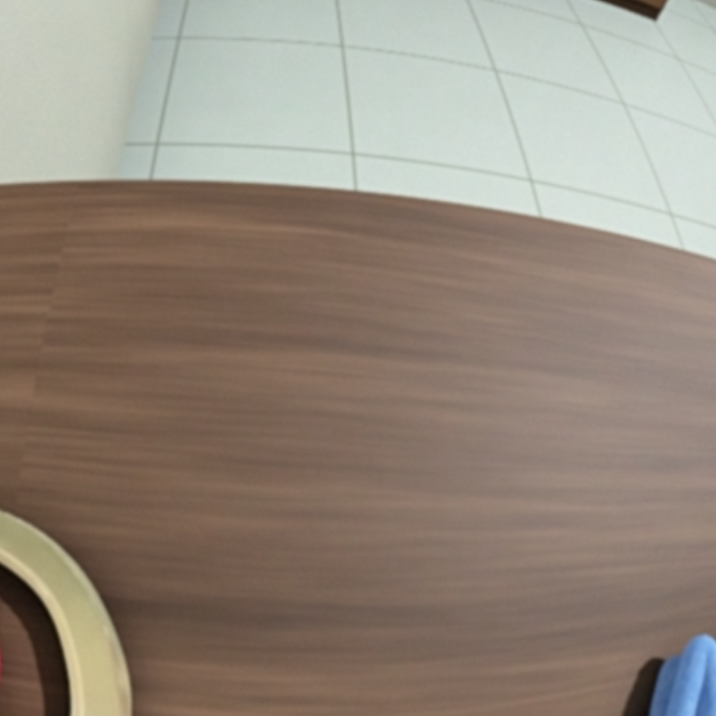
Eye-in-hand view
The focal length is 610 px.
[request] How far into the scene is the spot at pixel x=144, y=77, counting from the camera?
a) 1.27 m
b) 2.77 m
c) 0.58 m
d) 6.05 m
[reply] a
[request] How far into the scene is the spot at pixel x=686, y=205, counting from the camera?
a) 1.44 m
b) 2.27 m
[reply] a
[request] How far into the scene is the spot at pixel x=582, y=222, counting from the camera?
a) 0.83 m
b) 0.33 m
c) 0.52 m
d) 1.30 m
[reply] d
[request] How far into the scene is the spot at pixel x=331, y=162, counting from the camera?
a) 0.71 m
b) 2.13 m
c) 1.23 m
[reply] c
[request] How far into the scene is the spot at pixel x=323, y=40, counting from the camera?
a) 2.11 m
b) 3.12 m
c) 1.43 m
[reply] c
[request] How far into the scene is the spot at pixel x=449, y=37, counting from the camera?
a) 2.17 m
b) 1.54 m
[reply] b
